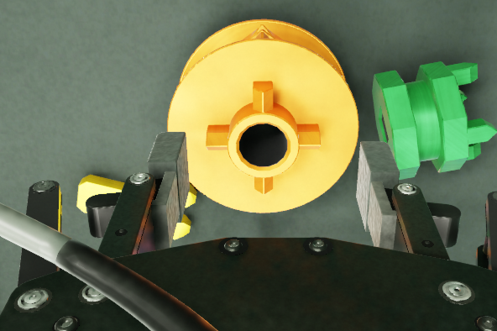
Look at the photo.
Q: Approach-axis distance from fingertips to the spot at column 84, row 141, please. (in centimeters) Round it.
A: about 6 cm
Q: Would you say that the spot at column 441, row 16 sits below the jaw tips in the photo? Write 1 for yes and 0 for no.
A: 0
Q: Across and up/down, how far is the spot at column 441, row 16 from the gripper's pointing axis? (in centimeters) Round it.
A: right by 6 cm, then up by 3 cm
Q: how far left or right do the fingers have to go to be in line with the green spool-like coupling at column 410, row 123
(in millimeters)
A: right by 44 mm
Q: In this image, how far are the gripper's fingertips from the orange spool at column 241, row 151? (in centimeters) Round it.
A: about 2 cm
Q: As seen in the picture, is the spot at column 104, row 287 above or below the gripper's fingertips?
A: below
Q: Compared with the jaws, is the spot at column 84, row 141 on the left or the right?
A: left
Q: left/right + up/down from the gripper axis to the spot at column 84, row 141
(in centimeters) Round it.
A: left by 7 cm, then down by 2 cm
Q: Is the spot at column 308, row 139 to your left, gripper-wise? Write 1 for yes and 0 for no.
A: 0
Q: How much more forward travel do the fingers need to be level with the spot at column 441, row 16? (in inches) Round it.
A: about 2 in
